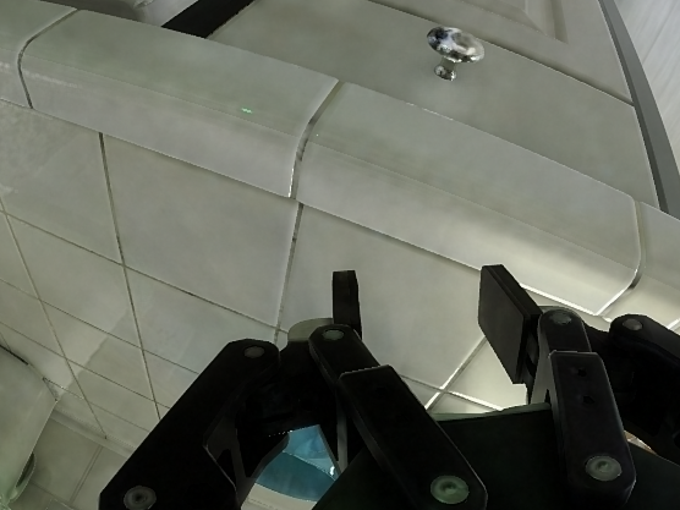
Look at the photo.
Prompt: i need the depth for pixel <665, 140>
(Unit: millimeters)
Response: It's 332 mm away.

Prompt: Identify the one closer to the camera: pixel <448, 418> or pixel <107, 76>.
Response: I'd say pixel <448, 418>.

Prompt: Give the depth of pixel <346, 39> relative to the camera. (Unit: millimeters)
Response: 315 mm or so.

